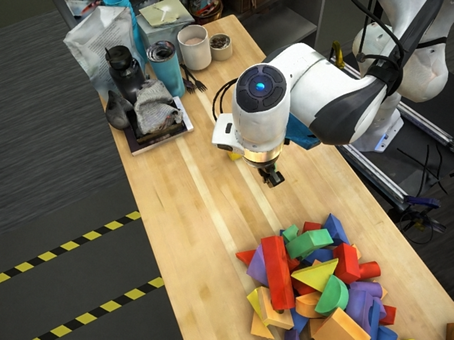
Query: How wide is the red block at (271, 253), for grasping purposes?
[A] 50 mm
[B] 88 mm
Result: A
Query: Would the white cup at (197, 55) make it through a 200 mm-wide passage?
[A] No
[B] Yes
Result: B
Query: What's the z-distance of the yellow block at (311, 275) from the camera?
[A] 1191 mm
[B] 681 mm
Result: B
